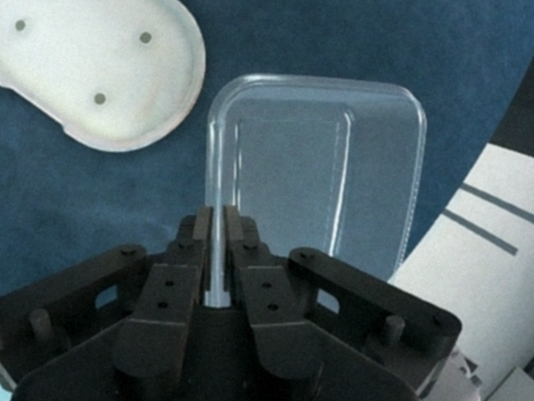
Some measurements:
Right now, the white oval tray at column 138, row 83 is 12.0 centimeters from the gripper tips.
